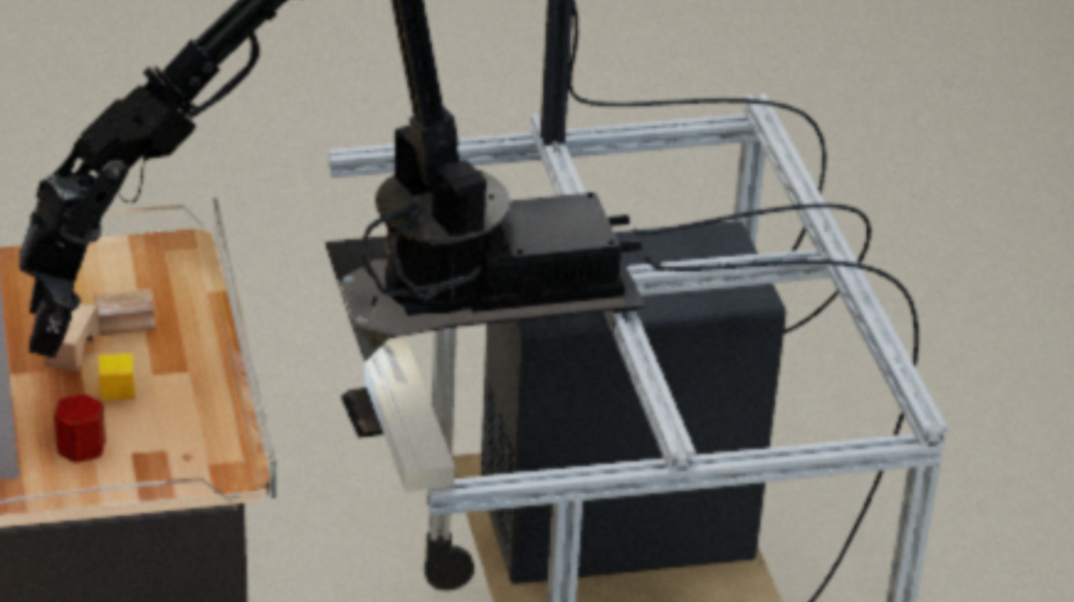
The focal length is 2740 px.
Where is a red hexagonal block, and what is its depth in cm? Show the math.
Position in the image: (80, 430)
Opposite edges: (76, 395), (83, 460)
Size in pixels = sqrt((83 - 76)**2 + (460 - 395)**2) = 65 px
Physical size ~ 5.4 cm
Depth = focal length * physical size / size in pixels = 2740 * 5.4 / 65 = 227.6 cm
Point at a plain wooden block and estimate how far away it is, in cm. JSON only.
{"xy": [129, 317], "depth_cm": 238.1}
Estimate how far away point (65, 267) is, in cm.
218.1
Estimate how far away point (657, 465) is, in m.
2.218
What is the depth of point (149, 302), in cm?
237.5
